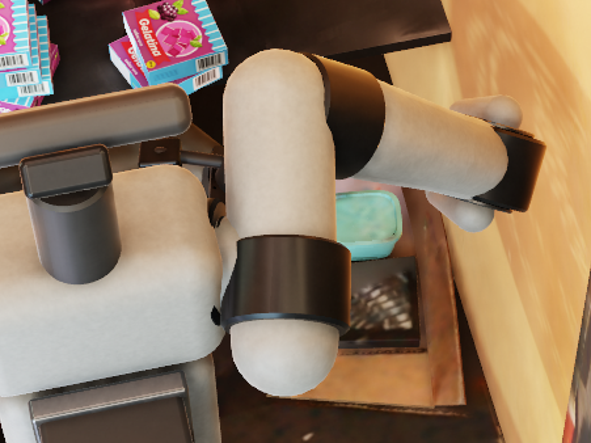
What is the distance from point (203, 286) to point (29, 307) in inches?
4.94

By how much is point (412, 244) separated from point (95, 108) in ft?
3.94

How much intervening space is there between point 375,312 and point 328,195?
945 millimetres

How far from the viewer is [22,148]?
1360mm

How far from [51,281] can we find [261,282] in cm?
15.0

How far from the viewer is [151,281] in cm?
146.7

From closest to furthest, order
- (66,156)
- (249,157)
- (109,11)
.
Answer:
(66,156) < (249,157) < (109,11)

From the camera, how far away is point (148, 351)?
1.53m

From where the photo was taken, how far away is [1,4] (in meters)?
2.14

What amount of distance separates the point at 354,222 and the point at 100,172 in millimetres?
1151

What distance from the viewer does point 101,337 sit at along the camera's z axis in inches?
58.91

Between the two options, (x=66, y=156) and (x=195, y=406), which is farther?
(x=195, y=406)

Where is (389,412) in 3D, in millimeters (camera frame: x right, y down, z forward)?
(110, 223, 2401)

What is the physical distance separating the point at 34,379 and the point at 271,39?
79.8 centimetres

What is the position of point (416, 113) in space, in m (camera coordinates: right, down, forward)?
(0.094, -0.084, 1.600)

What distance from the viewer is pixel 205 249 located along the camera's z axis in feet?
4.85

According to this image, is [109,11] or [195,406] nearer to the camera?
[195,406]

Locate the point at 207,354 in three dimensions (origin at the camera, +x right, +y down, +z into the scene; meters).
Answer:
(-0.067, 0.101, 1.556)

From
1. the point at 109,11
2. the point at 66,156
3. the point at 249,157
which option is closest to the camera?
the point at 66,156

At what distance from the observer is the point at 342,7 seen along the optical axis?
89.01 inches

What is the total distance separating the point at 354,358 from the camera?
2437 millimetres

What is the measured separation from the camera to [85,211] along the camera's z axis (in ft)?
4.56
